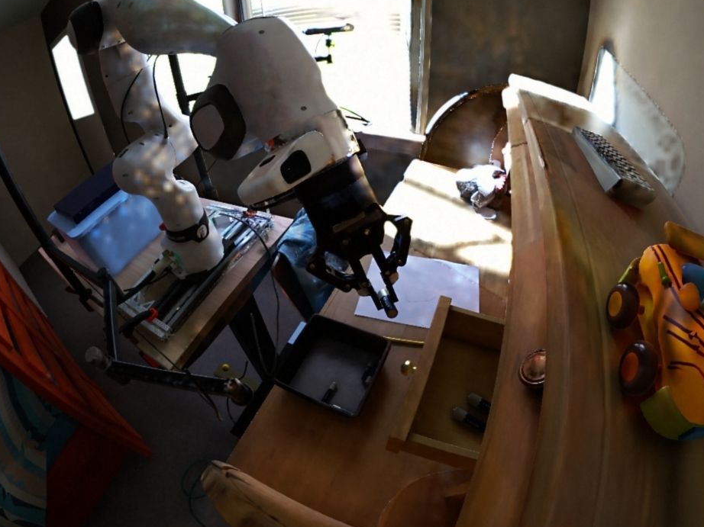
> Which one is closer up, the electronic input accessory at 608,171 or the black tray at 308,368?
electronic input accessory
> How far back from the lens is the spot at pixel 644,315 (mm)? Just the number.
127
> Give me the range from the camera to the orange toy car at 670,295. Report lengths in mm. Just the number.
102
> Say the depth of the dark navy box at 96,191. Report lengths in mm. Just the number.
757
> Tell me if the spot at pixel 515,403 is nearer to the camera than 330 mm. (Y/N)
Y
